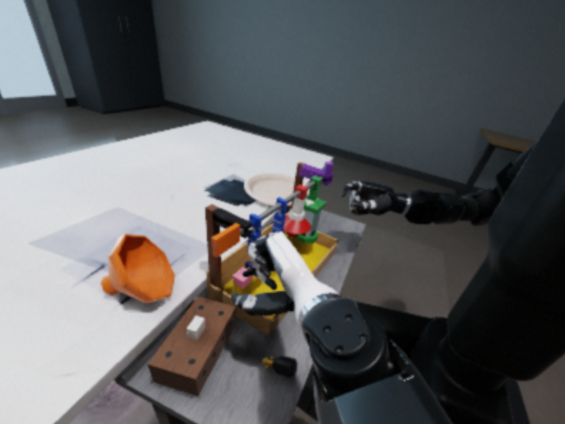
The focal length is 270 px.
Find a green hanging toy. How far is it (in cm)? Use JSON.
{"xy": [310, 206], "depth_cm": 60.9}
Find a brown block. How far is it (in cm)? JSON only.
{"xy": [186, 366], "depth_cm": 37.4}
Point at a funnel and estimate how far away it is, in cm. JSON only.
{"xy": [134, 271], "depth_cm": 46.9}
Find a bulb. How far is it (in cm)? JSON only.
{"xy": [277, 364], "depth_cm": 43.4}
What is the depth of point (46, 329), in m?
0.385
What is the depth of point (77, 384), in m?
0.336
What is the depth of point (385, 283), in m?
1.718
